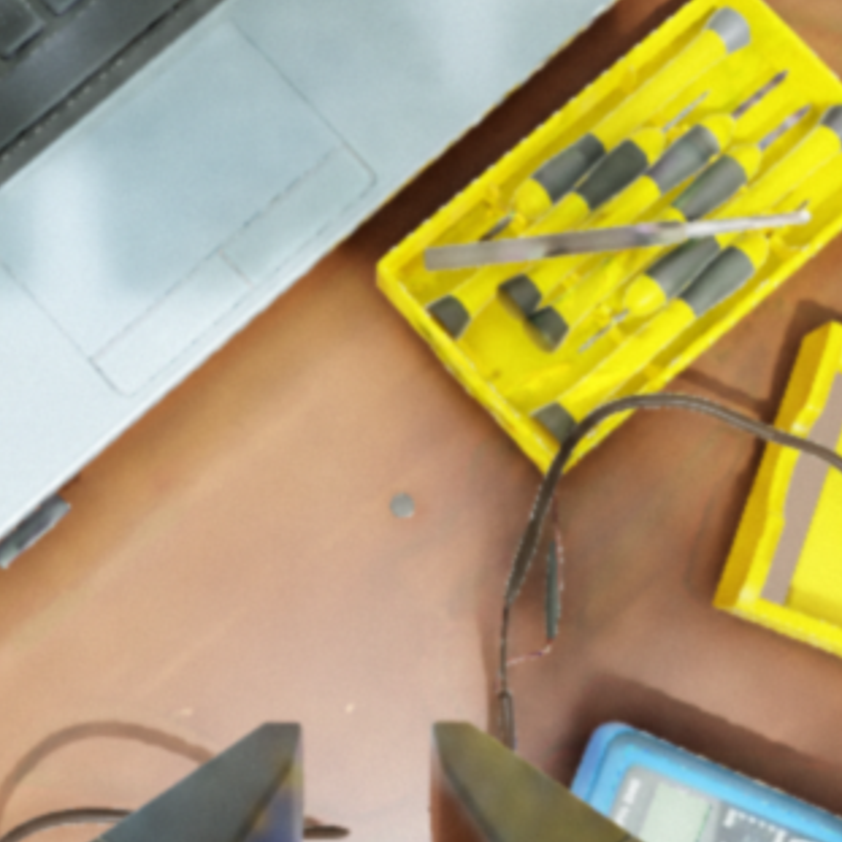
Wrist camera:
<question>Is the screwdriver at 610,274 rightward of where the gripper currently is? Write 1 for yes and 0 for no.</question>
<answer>1</answer>
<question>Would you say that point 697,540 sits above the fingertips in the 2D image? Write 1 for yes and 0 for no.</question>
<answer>1.</answer>
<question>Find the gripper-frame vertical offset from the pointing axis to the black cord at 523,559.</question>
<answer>Move 2.3 centimeters down.</answer>
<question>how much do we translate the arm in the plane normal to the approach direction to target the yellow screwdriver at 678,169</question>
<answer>8.8 centimeters right and 7.7 centimeters up.</answer>
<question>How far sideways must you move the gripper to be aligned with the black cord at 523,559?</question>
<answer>4.0 centimeters right, approximately.</answer>
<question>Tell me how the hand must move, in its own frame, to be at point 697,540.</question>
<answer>Move 9.4 centimeters right, 2.6 centimeters down and 18.2 centimeters forward.</answer>
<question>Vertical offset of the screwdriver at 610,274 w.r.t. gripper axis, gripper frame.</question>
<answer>Around 4.8 centimeters up, I think.</answer>
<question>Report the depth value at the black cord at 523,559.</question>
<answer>It's 26.7 centimeters away.</answer>
